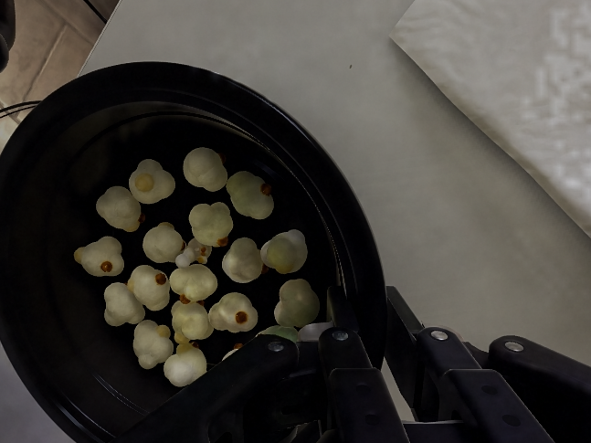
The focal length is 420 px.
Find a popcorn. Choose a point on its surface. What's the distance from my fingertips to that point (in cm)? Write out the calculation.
Where the fingertips would meet: at (358, 308), depth ≈ 16.4 cm
Popcorn: at (151, 191), depth ≈ 19.5 cm
Forward = object depth - fingertip depth = 19.5 - 16.4 = 3.1 cm
Right of the fingertips ≈ -9.2 cm
Down from the fingertips ≈ -4.7 cm
Total distance = √(forward² + right² + down²) = √(3.1² + (-9.2)² + (-4.7)²) = 10.8 cm
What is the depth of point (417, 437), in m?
0.083
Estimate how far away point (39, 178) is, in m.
0.182
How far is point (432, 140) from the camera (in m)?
0.197
